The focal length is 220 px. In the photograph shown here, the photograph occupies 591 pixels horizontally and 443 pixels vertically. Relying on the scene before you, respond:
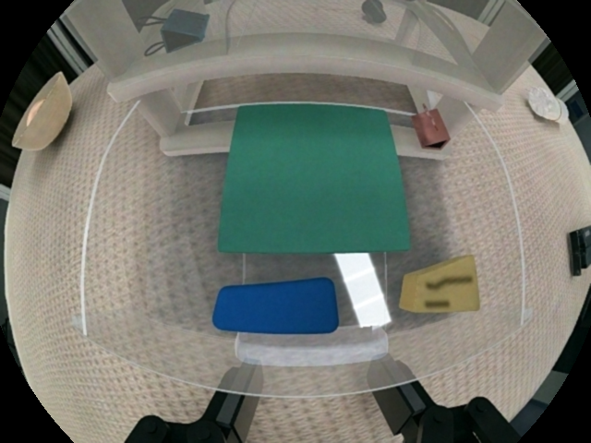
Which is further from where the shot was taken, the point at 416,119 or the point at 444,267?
the point at 416,119

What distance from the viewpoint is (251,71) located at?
0.225 ft

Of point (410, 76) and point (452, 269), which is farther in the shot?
point (452, 269)

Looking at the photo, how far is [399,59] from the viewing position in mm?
63

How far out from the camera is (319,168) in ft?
0.36

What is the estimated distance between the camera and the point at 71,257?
0.369ft

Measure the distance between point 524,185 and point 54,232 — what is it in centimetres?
48.4

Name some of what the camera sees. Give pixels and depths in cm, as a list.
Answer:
- yellow block [439, 279]: 8.6 cm
- reddish-brown hollow box [429, 125]: 11.5 cm

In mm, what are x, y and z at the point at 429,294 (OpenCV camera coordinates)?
(63, 35, 84)

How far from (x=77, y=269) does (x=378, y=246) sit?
22.5 centimetres

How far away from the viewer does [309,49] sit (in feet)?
0.21

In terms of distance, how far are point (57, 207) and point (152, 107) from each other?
17.4cm

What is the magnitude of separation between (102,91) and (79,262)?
0.22 meters

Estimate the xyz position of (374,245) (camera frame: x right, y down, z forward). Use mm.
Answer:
(39, 12, 101)

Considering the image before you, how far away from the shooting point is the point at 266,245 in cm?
10.1

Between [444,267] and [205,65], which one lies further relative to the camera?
[444,267]

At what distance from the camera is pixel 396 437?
0.278ft

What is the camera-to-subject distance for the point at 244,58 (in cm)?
6.2
